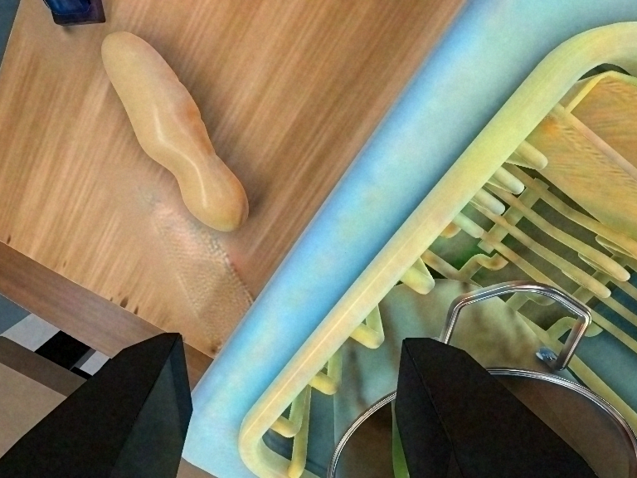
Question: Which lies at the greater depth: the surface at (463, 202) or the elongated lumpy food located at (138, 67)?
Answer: the elongated lumpy food located at (138, 67)

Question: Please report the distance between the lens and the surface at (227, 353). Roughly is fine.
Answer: 13 cm

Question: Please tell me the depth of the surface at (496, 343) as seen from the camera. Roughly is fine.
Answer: 12 cm

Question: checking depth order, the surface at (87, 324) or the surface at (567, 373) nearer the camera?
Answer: the surface at (567, 373)

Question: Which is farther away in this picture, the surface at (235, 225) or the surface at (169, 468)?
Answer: the surface at (235, 225)

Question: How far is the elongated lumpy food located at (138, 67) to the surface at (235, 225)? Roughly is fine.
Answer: 8 cm

